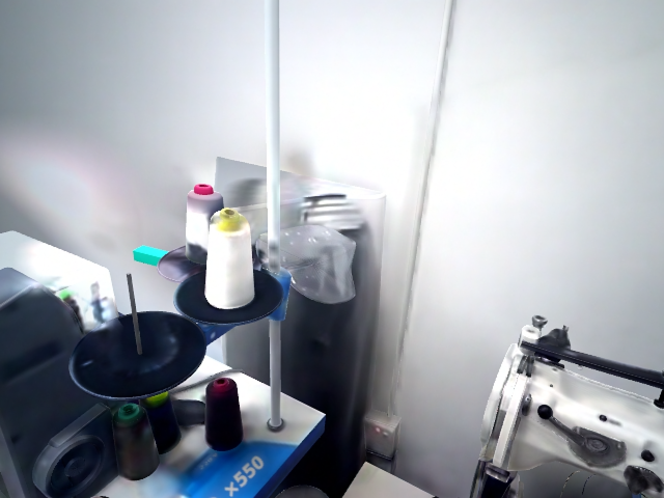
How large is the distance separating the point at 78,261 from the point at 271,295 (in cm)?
32.6

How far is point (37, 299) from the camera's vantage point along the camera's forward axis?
0.57 m

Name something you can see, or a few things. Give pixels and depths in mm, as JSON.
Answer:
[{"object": "white thread cone", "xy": [229, 274], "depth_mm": 583}, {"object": "thread stand", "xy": [166, 341], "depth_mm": 526}, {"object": "wall switch", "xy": [382, 434], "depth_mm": 1261}, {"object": "clear plastic cover", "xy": [331, 278], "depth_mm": 873}, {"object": "dark thread cone", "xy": [224, 413], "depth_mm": 757}]

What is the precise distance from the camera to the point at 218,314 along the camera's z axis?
58.6 centimetres

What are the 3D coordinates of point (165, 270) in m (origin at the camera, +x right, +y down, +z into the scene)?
(-0.255, 0.033, 0.715)

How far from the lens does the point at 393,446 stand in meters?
1.26

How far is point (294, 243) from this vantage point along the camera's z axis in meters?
0.85

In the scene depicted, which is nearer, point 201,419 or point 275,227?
point 275,227

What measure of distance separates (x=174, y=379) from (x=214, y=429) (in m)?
0.33

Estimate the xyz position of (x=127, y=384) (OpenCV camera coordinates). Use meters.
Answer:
(-0.206, 0.136, 0.469)

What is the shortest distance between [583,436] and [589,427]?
0.01 metres

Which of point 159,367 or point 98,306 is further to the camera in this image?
point 98,306

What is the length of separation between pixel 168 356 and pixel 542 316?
0.46 meters

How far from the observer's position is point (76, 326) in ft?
2.05

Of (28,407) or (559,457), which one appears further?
(28,407)

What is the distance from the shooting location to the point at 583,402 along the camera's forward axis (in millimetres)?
514

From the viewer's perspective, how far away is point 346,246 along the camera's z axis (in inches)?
35.57

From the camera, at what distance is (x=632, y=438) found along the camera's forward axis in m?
0.49
